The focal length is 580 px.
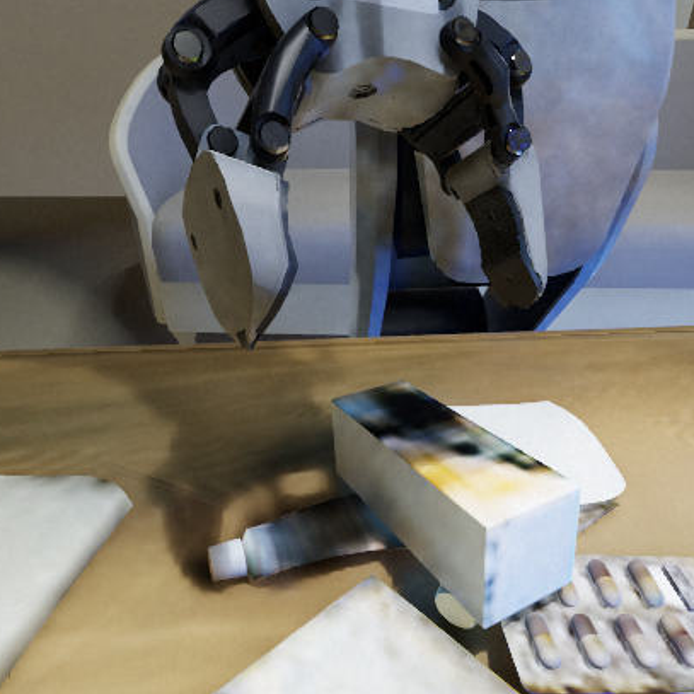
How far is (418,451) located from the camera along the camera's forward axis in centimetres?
21.9

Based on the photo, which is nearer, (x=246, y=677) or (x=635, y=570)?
(x=246, y=677)

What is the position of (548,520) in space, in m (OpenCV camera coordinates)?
(0.066, 0.057, 0.184)

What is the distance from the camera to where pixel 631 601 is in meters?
0.211

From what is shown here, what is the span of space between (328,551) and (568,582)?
0.094 meters

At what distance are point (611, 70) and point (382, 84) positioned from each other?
0.266m

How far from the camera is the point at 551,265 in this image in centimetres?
46.2

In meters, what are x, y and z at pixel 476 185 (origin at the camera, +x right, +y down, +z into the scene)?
(0.043, -0.053, 0.193)

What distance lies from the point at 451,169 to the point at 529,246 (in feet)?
0.130

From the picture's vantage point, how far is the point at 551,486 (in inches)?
7.42

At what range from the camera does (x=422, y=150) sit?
8.20 inches

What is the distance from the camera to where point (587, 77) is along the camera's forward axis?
37.2 cm

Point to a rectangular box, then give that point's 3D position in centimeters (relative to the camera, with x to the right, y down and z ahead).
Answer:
(425, 462), at (2.9, 4.3, 21.0)

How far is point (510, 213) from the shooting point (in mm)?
187

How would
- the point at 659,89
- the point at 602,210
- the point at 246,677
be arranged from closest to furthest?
1. the point at 246,677
2. the point at 659,89
3. the point at 602,210

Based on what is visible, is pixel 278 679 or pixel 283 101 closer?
pixel 283 101

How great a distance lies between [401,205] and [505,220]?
11.64 inches

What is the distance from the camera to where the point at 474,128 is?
183 millimetres
